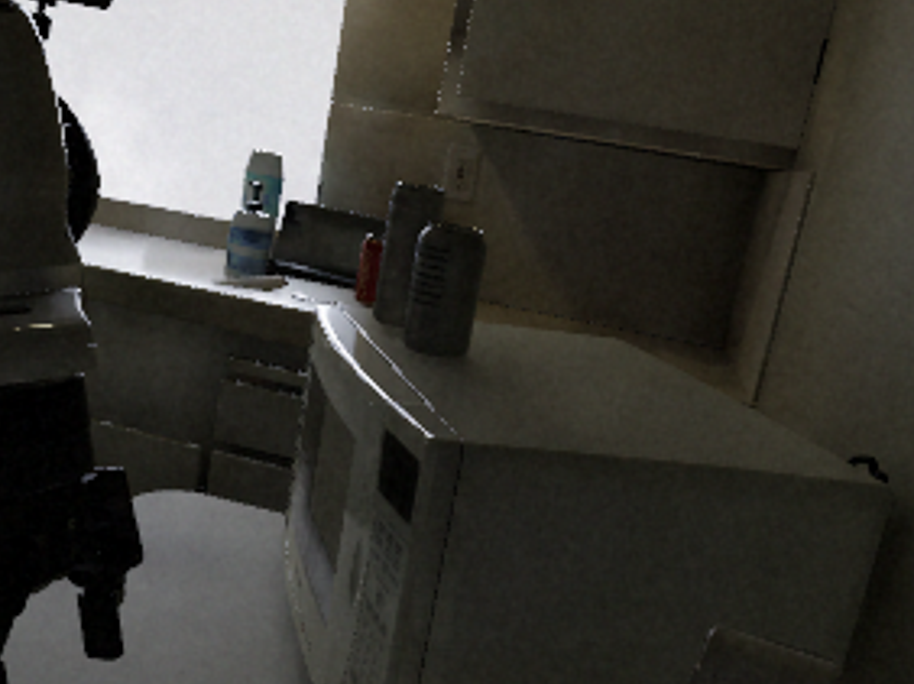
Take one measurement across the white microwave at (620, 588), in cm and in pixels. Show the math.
Real size ≈ 54.1 cm
Edges: (282, 546), (858, 618)
Apparent size = √((858 − 282)² + (618 − 546)²) = 580 px
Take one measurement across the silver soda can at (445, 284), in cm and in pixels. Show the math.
Real size ≈ 12.4 cm
Edges: (433, 356), (456, 224)
Apparent size = √((456 − 433)² + (356 − 224)²) = 134 px
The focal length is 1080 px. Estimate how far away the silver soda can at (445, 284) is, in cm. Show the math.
Distance = focal length × real size / apparent size = 1080 × 12.4 / 134 = 99.9 cm
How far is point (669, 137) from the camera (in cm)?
179.4
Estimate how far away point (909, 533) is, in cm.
80.2
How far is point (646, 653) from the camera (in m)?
0.817
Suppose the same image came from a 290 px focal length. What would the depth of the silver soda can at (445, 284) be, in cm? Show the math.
Distance = focal length × real size / apparent size = 290 × 12.4 / 134 = 26.8 cm
